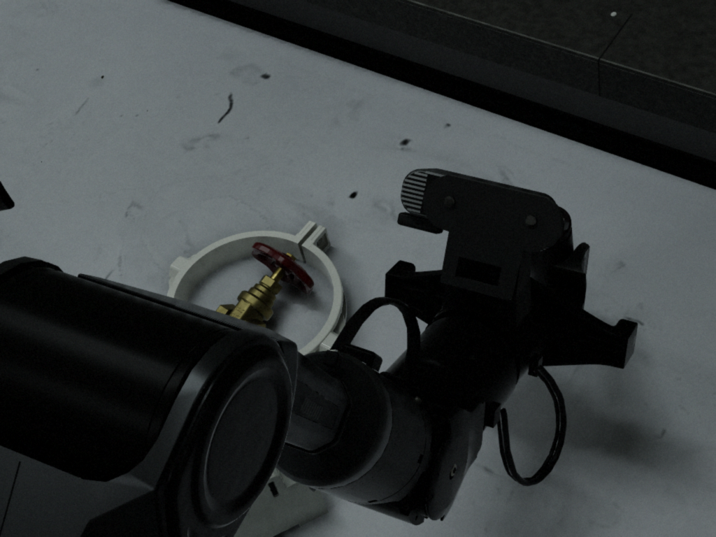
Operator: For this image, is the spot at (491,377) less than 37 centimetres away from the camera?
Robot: no
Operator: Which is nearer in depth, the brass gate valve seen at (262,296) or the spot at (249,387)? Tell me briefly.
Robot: The spot at (249,387).
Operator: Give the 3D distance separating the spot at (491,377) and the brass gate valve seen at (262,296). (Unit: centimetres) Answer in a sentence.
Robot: They're about 25.5 centimetres apart.
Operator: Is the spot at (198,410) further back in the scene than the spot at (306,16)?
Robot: no
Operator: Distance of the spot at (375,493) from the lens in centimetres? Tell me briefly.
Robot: Around 58.5 centimetres.
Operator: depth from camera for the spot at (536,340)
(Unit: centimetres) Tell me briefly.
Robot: Somewhere near 72.7 centimetres.
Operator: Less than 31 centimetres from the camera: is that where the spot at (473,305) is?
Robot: no
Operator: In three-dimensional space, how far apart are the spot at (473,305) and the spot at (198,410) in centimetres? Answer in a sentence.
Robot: They're about 35.9 centimetres apart.
